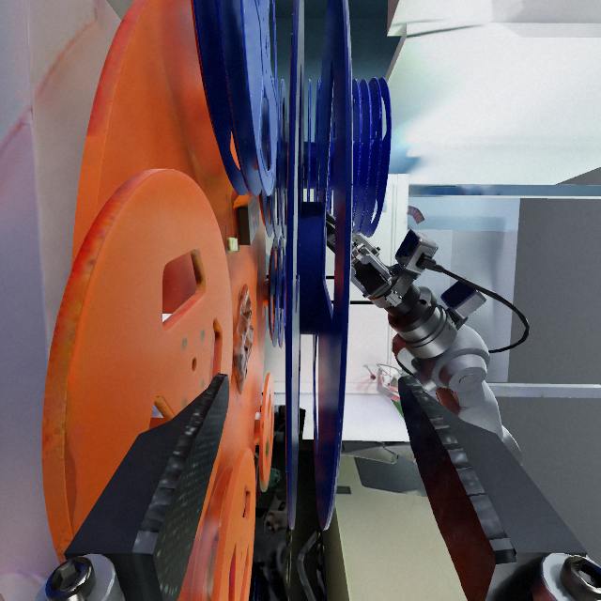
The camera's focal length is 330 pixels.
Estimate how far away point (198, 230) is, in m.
0.26
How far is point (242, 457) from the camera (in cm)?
47.3
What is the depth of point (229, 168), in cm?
35.9
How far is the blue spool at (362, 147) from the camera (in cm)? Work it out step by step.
Physical span ≈ 29.1 cm
Opposite edges: (360, 227), (364, 79)
Apparent span = √((364 − 360)² + (227 − 79)²) = 148 px
Depth = focal length × physical span / apparent span = 330 × 29.1 / 148 = 64.9 cm
